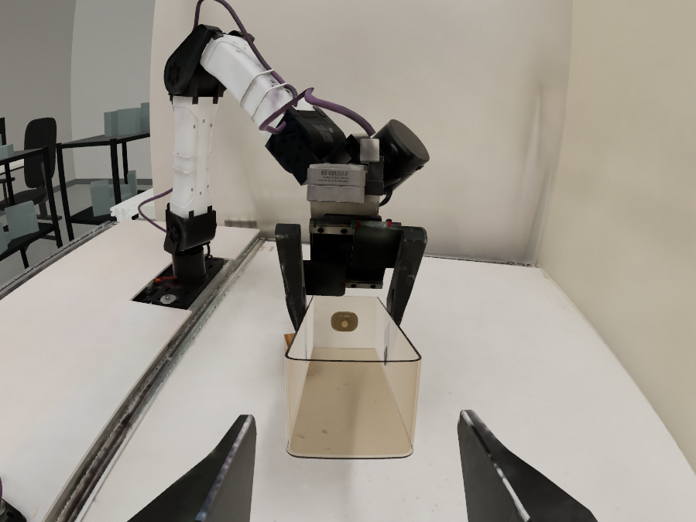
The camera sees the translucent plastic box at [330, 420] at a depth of 17.8 centimetres.
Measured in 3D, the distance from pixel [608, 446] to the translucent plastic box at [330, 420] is 39.6 centimetres.
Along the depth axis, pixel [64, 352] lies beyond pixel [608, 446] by 7.4 centimetres.
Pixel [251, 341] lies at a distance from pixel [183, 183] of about 26.9 centimetres.
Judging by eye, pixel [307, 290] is 35.6 centimetres from the camera.
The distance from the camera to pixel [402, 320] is 57.7 centimetres.
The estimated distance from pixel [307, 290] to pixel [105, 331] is 36.0 centimetres.
